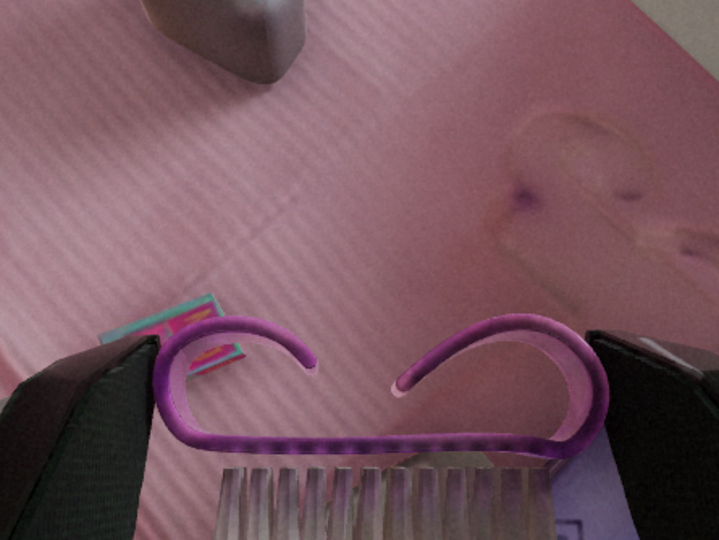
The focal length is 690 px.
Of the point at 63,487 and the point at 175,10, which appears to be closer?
the point at 63,487

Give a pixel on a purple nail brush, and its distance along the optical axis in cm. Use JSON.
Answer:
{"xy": [503, 514], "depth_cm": 9.1}

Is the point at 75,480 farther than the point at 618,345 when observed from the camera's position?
No

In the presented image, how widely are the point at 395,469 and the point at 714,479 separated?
38mm

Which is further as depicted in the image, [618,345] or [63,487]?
[618,345]

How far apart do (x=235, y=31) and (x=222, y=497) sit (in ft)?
0.31

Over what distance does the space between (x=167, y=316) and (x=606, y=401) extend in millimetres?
88

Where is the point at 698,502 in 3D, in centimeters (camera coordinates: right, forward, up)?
(3.7, 7.5, -2.5)

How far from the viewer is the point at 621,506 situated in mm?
131

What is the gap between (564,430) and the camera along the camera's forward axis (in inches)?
4.05

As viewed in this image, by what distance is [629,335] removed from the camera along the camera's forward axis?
0.10 m

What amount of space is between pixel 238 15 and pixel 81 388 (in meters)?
0.09

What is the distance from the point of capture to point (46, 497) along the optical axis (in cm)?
6.1

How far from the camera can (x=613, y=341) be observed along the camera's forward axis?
100 mm

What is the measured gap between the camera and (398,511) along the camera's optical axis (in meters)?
0.09

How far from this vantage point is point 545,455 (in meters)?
0.10

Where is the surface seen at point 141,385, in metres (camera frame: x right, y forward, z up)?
(-0.030, 0.093, -0.016)

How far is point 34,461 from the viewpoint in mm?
63
